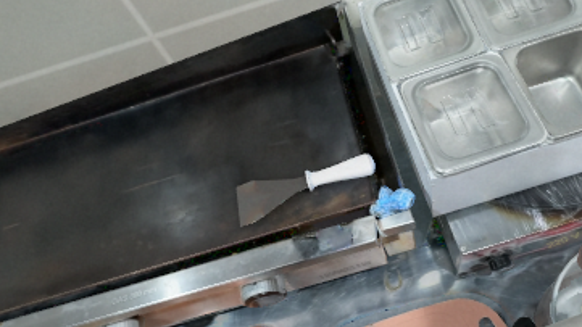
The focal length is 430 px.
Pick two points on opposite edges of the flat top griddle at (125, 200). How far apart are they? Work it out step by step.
Real size ~ 46.9 cm
Opposite edges: (91, 93), (165, 325)
Size in pixels = sqrt((165 - 91)**2 + (325 - 93)**2) = 244 px
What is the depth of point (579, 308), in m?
0.751
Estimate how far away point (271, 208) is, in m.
0.686
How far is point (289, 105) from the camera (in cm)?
79.4
